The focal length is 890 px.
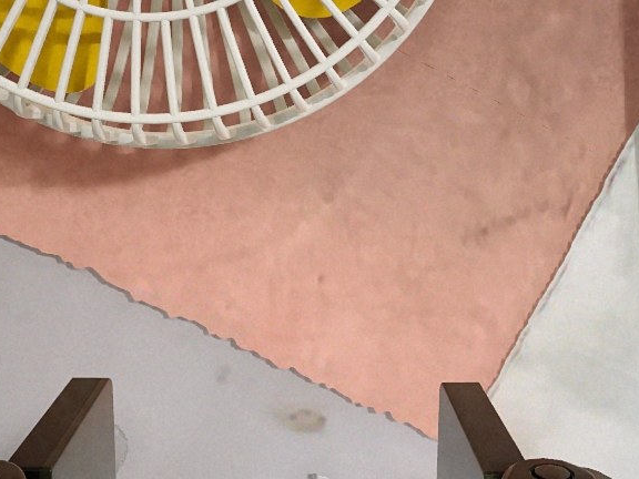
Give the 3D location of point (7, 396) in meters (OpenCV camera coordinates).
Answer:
(-0.096, 0.048, 0.270)

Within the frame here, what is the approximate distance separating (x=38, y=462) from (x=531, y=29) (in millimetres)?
193

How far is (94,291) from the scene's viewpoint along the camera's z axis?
0.265m

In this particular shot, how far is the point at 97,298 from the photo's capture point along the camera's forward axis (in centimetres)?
26.6

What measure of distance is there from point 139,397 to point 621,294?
5.96 inches

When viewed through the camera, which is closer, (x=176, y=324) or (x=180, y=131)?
(x=180, y=131)

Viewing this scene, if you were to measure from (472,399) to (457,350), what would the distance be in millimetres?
132

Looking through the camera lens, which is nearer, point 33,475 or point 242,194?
point 33,475

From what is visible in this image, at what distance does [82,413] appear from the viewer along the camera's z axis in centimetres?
13.5

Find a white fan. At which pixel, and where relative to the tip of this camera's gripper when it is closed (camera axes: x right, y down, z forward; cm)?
(52, 53), offset (-5.6, -7.8, 5.2)

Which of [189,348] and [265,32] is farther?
[189,348]

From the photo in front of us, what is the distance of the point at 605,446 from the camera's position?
0.927 feet

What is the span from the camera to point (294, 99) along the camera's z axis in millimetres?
205

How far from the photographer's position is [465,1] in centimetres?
25.4

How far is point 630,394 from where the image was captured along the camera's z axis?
0.279 meters

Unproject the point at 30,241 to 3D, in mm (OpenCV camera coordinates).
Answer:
(-84, 0, 257)

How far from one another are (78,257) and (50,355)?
1.30 inches

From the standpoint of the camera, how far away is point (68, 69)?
0.199 m
